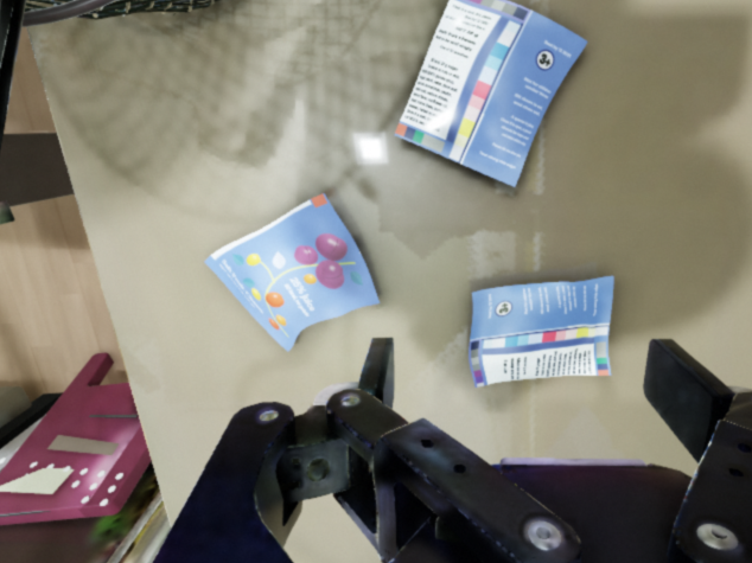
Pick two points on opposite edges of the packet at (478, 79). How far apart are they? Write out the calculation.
Real span ≈ 6.3 cm
Edges: (425, 56), (546, 109)
Span in pixels = √((546 - 425)² + (109 - 56)²) = 132 px
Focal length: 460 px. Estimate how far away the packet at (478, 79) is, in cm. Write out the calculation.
Distance = focal length · real span / span in pixels = 460 · 6.3 / 132 = 22.0 cm
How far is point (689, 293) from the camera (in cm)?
25.8
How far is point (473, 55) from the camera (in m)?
0.212
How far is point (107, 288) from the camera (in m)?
0.258
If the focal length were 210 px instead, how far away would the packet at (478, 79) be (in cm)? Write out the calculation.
Distance = focal length · real span / span in pixels = 210 · 6.3 / 132 = 10.0 cm
